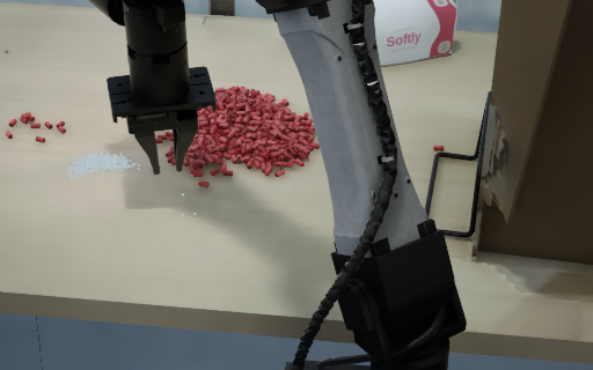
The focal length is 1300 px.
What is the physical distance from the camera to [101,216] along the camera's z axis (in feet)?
4.28

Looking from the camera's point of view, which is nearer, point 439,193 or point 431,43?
point 439,193

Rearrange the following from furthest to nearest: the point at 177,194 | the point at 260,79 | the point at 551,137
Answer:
the point at 260,79 → the point at 177,194 → the point at 551,137

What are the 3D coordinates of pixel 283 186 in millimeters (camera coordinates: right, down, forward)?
(-14, 2, 1356)

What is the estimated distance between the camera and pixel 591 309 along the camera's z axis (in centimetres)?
118.7

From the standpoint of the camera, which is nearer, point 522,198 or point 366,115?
point 366,115

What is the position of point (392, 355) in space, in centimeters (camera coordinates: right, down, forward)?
(7.3, 13.0, 99.5)

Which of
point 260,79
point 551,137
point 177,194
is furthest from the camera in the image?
point 260,79

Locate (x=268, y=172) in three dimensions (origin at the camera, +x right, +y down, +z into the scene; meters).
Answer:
(-0.030, -0.013, 1.368)

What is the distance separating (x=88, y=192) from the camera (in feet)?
4.41

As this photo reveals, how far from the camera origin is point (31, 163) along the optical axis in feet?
4.56

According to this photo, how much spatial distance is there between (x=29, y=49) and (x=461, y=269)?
0.67 meters

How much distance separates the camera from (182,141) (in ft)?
4.21

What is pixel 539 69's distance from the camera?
1.06m

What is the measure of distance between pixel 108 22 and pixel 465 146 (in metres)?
0.52

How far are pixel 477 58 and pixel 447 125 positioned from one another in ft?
0.57

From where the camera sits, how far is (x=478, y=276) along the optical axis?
1.23 m

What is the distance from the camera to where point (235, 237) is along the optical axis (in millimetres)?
1277

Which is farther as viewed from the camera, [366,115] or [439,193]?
[439,193]

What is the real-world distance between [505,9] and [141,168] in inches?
18.39

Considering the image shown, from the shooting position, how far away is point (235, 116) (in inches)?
56.90

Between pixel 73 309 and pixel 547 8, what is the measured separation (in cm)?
50.6

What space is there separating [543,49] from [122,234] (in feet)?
1.52
